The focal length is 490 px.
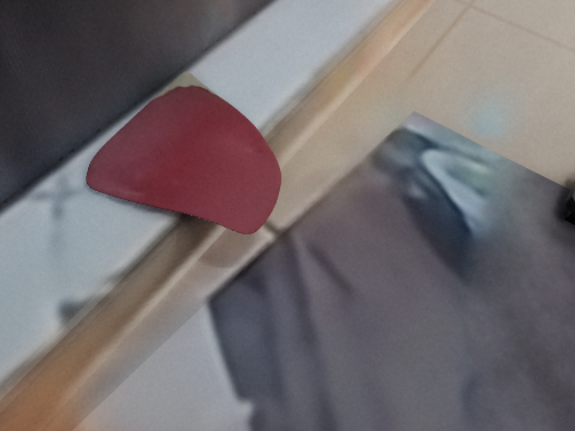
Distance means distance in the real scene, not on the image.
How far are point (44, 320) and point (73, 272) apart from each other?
0.033 metres

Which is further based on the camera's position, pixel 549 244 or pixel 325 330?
pixel 549 244

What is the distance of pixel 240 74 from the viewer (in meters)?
0.415

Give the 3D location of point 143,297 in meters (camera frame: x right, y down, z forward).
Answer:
(-0.098, 0.056, 0.331)

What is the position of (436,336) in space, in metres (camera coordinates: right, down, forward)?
(0.108, 0.088, 0.359)

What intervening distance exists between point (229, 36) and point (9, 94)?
0.701 feet

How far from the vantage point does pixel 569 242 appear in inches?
16.53

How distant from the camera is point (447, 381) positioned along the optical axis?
1.120ft

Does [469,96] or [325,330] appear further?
[469,96]

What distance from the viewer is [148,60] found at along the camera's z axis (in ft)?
1.211

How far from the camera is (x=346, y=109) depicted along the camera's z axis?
486 millimetres

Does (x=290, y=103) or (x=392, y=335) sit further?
(x=290, y=103)

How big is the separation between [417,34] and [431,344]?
0.366m

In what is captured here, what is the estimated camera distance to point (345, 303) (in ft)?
1.203

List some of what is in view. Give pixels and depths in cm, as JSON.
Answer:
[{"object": "dark red spreader", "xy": [186, 149], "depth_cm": 36.0}]

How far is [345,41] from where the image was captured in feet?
1.491

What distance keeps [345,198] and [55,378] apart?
0.256 metres

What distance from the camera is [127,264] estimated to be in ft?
1.003
